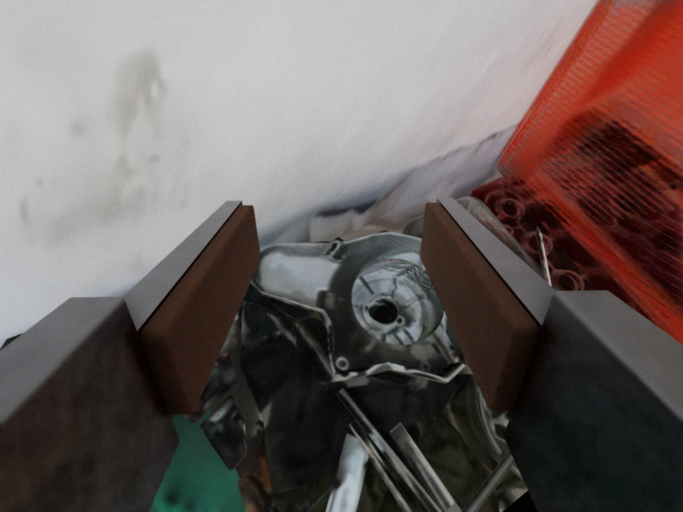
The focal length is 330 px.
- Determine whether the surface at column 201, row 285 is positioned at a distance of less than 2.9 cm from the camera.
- Nope
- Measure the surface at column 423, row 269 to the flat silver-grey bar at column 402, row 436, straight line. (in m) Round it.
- 0.16 m
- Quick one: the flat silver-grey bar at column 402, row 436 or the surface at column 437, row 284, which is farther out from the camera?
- The flat silver-grey bar at column 402, row 436
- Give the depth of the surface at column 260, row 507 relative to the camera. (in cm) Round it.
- 31 cm
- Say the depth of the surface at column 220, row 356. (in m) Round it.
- 0.36 m
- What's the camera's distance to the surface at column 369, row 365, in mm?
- 273 mm
